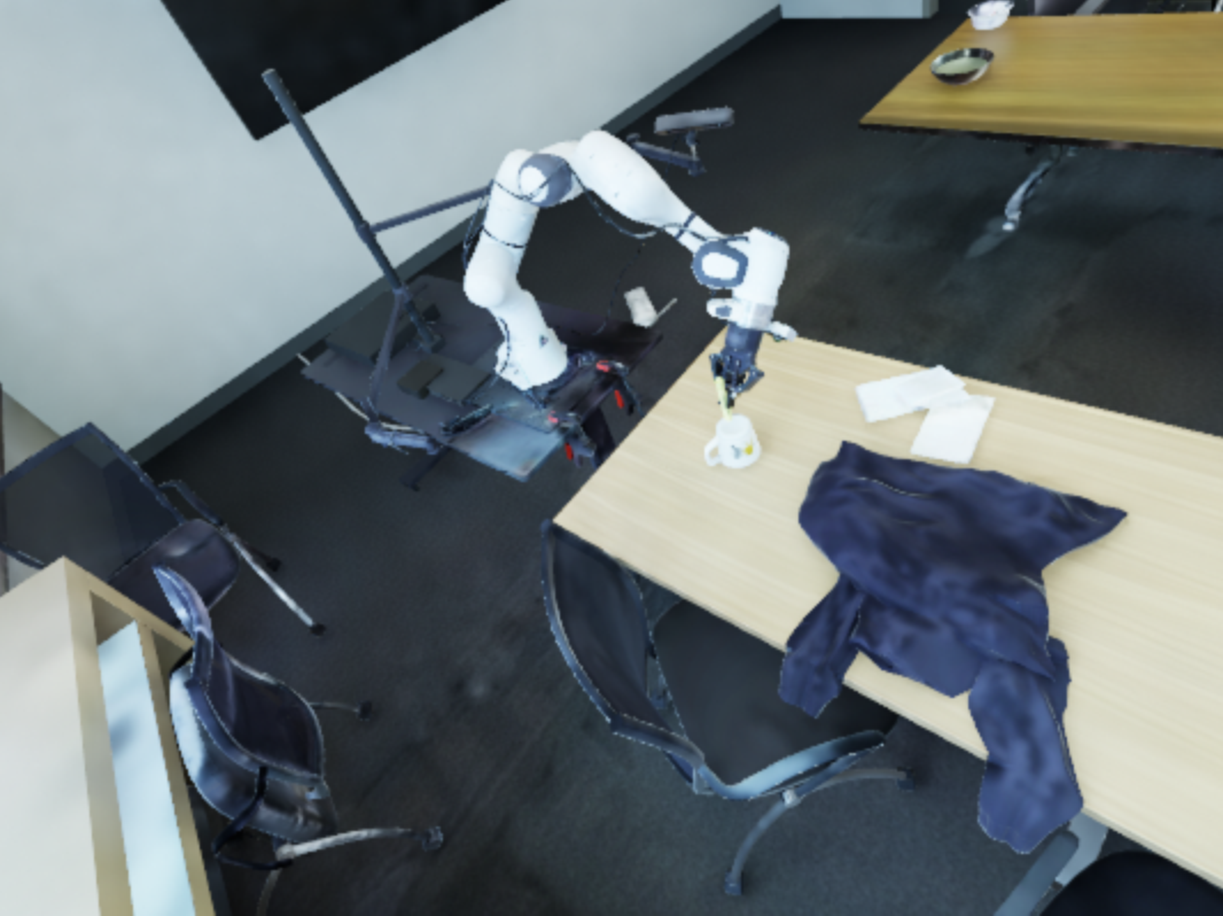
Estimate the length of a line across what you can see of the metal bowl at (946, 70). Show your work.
Actual size ≈ 20.4 cm
Opposite edges: (929, 66), (988, 66)
Apparent size = 988 - 929 = 59 px
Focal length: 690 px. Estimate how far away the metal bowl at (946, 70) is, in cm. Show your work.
Depth = focal length × actual size / apparent size = 690 × 20.4 / 59 = 238.6 cm
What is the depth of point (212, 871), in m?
1.997
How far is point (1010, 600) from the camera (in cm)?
110.9
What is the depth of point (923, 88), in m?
2.457
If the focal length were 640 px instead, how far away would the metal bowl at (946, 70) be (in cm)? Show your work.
Depth = focal length × actual size / apparent size = 640 × 20.4 / 59 = 221.3 cm
